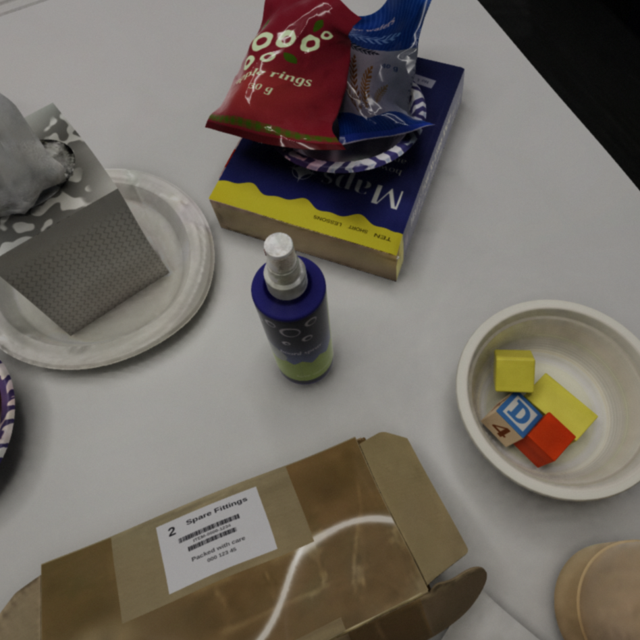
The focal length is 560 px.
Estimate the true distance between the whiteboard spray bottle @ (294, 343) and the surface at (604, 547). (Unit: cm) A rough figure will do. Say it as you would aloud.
twenty-six centimetres
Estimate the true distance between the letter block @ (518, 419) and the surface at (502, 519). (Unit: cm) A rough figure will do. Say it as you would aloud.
eight centimetres
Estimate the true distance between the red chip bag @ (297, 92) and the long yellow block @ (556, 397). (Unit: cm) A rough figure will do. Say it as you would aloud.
thirty-four centimetres
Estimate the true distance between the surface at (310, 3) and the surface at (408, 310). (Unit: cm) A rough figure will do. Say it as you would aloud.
twenty-eight centimetres
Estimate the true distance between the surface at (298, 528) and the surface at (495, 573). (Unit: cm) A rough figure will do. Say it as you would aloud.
sixteen centimetres
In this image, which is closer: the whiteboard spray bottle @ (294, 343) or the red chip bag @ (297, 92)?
the whiteboard spray bottle
